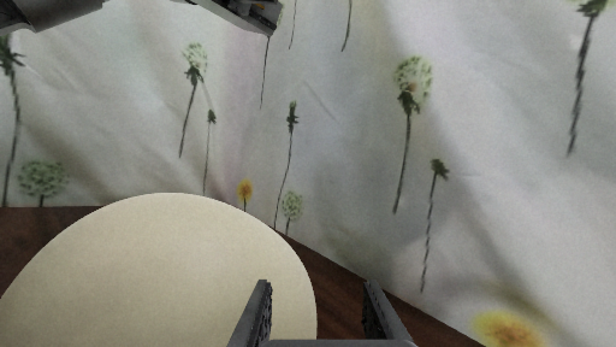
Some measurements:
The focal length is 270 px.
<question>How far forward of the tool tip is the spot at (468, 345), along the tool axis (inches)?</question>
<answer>9.0 inches more.</answer>
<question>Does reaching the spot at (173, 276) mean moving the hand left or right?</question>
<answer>Left, as far as I can tell.</answer>
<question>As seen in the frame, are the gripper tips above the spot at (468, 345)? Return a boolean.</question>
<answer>True.</answer>
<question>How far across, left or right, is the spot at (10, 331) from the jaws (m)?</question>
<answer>0.155 meters to the left to line up with the spot at (10, 331).</answer>
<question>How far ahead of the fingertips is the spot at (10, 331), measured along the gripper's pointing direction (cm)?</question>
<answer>Approx. 0.6 centimeters.</answer>
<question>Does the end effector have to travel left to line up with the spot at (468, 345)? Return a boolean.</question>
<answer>False</answer>
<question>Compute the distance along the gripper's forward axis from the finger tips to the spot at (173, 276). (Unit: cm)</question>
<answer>The spot at (173, 276): 2.2 centimeters.</answer>
